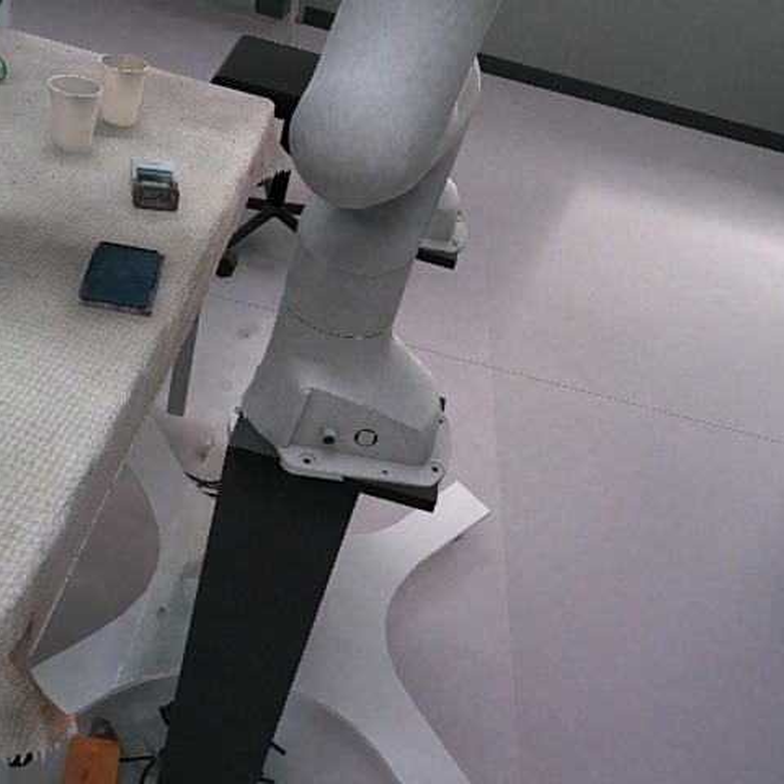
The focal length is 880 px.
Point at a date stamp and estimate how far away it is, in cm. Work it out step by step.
Pixel: (146, 178)
Opposite edges: (129, 182), (177, 186)
Span in the image = √((177 - 129)² + (186 - 182)²) = 48 px
Real span ≈ 6.6 cm
Distance from the camera = focal length × real span / span in the image = 880 × 6.6 / 48 = 121.0 cm
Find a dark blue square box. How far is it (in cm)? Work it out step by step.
Pixel: (108, 275)
Opposite edges: (83, 271), (158, 285)
Span in the image = √((158 - 83)² + (285 - 271)²) = 76 px
Real span ≈ 8.6 cm
Distance from the camera = focal length × real span / span in the image = 880 × 8.6 / 76 = 99.6 cm
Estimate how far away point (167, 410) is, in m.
1.957
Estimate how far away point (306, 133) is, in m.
0.624
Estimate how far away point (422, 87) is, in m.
0.618
